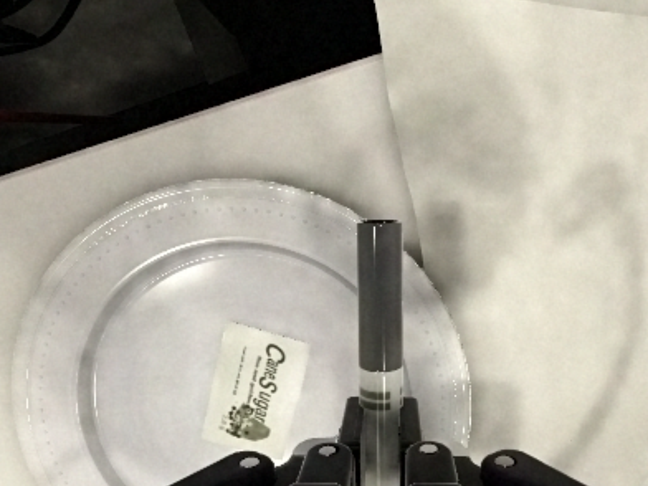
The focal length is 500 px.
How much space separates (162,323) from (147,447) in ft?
0.19

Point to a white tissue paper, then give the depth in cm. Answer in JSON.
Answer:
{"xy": [541, 126], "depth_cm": 19.4}

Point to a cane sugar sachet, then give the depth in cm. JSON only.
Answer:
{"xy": [260, 357], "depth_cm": 21.4}

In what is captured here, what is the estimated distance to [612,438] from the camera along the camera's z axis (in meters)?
0.20

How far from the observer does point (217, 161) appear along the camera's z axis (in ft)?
0.70

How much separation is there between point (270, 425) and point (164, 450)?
4.9 cm

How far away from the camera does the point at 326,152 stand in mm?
209

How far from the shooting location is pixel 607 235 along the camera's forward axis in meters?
0.19

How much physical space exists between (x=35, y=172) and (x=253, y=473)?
0.17 metres

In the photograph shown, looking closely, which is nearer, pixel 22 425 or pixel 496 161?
pixel 496 161

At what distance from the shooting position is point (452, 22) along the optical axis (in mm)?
195

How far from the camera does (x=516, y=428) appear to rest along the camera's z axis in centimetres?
20.3

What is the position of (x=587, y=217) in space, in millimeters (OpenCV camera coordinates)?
(107, -11, 193)

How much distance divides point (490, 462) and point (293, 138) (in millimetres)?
144

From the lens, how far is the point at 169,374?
22.3cm

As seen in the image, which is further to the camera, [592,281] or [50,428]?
[50,428]

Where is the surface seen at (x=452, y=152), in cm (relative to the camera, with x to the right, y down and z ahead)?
(5.1, -3.5, 19.9)

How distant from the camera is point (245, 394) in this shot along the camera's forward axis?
0.22 m
